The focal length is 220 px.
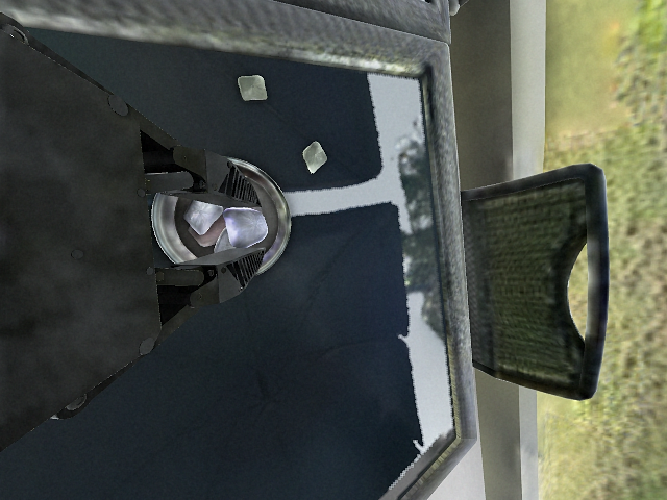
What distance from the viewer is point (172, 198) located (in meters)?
0.181

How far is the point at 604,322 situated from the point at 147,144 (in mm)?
705

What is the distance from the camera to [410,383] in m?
0.377

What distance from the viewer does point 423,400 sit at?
1.307 feet

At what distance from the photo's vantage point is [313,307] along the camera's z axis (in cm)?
27.5

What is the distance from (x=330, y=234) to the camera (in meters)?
0.280

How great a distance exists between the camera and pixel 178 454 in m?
0.216

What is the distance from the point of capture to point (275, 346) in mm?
255

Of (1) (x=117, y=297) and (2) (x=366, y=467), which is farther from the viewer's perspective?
(2) (x=366, y=467)

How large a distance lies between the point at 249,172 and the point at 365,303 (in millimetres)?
223

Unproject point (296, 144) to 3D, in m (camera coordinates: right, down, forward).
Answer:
(-0.042, -0.120, 0.249)

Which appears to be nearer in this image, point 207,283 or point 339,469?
point 207,283

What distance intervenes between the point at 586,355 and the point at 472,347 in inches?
8.37

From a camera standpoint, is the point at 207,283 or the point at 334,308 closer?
the point at 207,283

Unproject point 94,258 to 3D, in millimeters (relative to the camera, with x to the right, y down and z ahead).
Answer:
(-61, 2, 56)

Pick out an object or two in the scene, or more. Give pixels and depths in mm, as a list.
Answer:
- chair (552, 222): 428 mm
- pinkish slab (213, 239): 208 mm

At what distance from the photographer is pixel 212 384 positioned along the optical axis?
0.226m

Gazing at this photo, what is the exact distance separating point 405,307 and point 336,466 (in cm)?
24.6
